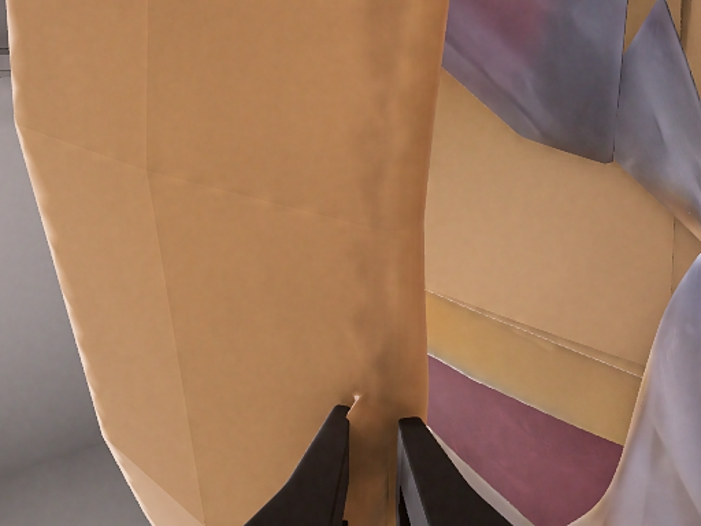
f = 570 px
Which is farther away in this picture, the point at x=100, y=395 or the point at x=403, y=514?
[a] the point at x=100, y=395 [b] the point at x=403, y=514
a
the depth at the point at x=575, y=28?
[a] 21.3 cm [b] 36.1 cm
b
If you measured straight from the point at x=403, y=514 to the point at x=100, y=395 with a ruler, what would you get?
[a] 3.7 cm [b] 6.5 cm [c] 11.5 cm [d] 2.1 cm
c
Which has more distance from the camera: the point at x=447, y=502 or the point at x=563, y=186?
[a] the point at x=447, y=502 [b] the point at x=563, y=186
b
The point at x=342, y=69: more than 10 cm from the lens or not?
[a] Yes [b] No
b
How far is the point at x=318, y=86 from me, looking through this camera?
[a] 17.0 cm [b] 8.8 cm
b
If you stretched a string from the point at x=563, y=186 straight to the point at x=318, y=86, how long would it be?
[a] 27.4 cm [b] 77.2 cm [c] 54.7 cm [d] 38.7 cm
d
